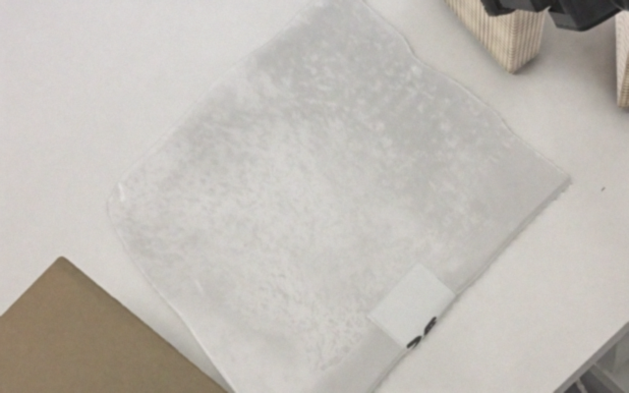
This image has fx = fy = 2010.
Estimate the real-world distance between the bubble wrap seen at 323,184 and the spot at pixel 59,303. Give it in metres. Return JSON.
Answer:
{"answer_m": 0.22}
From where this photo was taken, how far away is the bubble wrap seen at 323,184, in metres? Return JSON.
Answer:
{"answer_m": 1.31}
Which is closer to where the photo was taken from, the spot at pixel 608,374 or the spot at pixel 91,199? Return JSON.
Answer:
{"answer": "spot at pixel 91,199"}
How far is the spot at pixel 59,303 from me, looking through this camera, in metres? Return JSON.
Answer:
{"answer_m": 1.18}
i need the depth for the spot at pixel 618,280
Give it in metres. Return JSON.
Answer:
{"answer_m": 1.28}
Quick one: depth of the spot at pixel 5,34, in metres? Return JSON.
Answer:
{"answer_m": 1.39}
